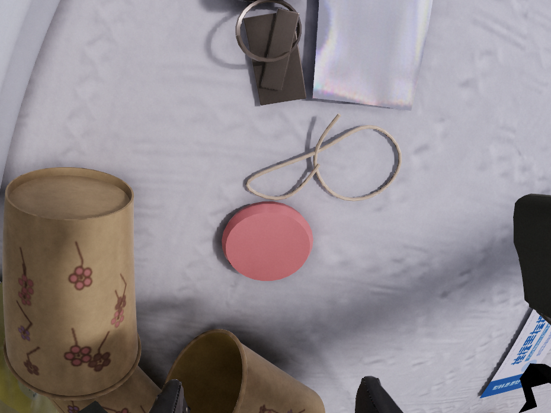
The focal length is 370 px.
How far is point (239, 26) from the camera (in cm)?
10.8
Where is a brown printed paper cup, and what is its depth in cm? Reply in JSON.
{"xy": [54, 255], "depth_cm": 11.4}
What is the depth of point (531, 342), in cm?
22.3
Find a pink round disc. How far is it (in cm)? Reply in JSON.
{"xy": [284, 245], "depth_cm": 16.5}
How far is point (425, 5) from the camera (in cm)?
10.9
